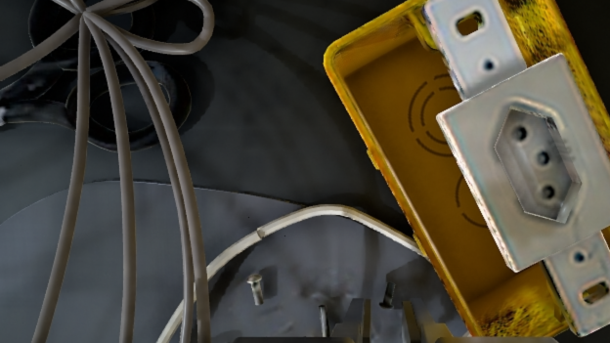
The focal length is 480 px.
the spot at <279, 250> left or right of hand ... left
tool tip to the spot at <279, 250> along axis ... 0.4 inches
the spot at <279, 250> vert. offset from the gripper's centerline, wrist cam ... up by 0.9 inches
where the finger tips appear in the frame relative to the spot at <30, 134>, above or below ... below
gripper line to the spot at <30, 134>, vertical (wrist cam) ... up by 2.7 inches
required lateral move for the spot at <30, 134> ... left
